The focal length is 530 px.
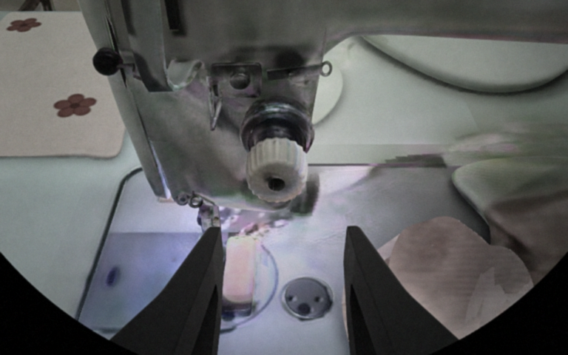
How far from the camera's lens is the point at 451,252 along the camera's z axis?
0.883ft

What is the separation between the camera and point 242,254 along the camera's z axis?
27.7 centimetres

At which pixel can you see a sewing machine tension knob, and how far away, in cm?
(271, 172), 15.3 cm

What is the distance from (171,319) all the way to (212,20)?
0.09 metres

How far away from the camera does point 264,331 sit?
0.26 meters

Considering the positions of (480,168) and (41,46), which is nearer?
(480,168)

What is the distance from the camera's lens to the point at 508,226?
0.29 m

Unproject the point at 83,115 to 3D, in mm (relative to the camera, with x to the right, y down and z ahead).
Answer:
(-148, -46, 391)

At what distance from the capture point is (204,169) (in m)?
0.21

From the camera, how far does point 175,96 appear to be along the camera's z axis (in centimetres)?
17.3

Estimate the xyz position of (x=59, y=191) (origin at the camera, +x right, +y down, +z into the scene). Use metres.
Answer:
(-0.140, 0.009, 0.331)

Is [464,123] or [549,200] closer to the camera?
[549,200]

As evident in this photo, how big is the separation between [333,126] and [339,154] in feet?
0.11

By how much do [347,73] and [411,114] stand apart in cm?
7.3

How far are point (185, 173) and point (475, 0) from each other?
124mm

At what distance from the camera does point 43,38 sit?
1.579 feet

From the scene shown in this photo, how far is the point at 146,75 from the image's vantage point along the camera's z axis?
131 mm
